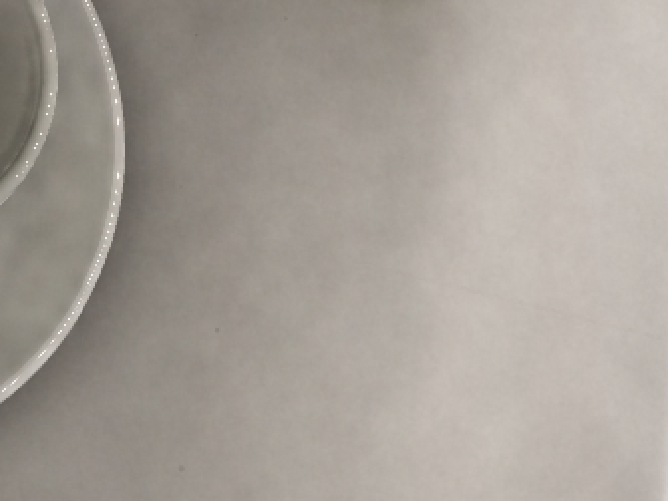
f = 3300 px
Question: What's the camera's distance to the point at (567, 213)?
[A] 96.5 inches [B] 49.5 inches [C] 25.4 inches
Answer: [C] 25.4 inches

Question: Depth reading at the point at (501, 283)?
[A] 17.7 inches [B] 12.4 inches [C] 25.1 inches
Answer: [C] 25.1 inches

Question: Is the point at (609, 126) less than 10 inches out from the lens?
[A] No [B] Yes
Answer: [A] No

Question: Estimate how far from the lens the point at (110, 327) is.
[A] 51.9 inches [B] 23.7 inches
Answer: [B] 23.7 inches

